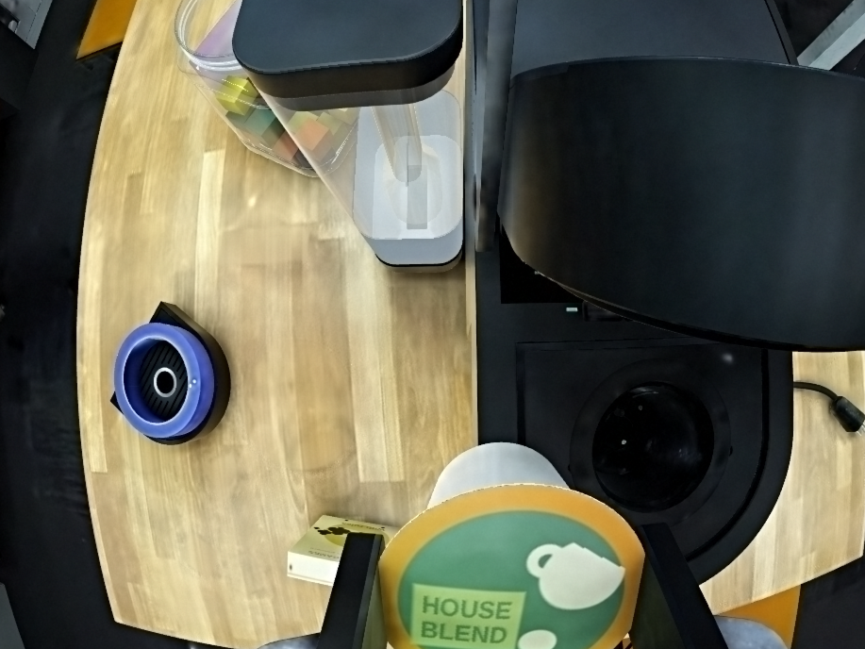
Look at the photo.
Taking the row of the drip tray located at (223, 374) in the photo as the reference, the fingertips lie below it.
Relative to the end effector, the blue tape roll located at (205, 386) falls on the left.
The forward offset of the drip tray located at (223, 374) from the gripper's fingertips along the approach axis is 298 mm.
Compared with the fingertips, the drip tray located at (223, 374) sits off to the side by 228 mm left.
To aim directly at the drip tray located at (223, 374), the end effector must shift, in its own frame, down.
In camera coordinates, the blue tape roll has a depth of 368 mm.
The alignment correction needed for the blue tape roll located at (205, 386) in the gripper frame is 230 mm left and 94 mm down.
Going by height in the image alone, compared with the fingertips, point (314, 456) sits higher.
